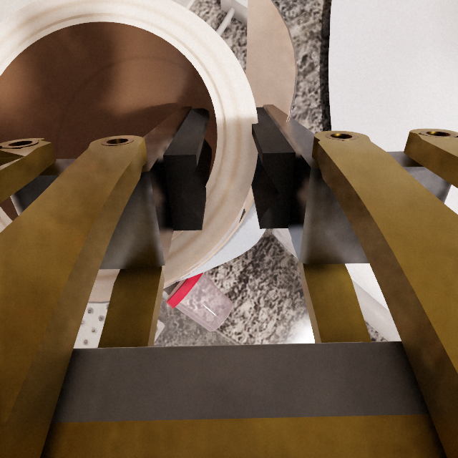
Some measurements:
Query: How far must the end effector travel sideways and vertically to aim directly at the small clear cup at x=206, y=312?
Result: That's 22 millimeters left and 202 millimeters down.
Query: How far is the small clear cup at x=206, y=312 beyond where the jaws currently end, along the gripper axis?
Result: Close to 87 millimeters.
